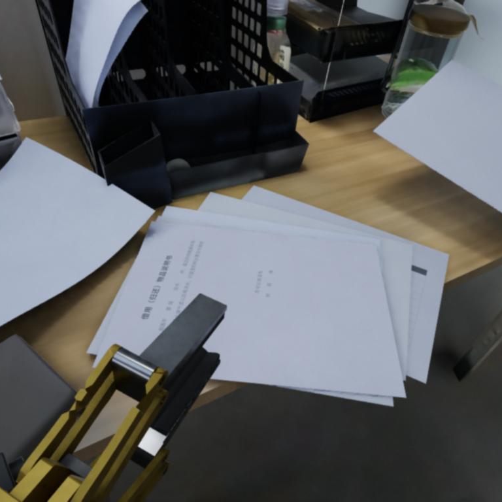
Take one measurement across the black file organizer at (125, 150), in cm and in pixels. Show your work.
Real size: about 34.6 cm
Edge pixels: (65, 112), (272, 58)
Size in the image = sqrt((272 - 65)^2 + (112 - 58)^2) = 214 px
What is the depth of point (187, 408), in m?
0.271
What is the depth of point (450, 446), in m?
1.084
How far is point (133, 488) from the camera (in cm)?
22.2
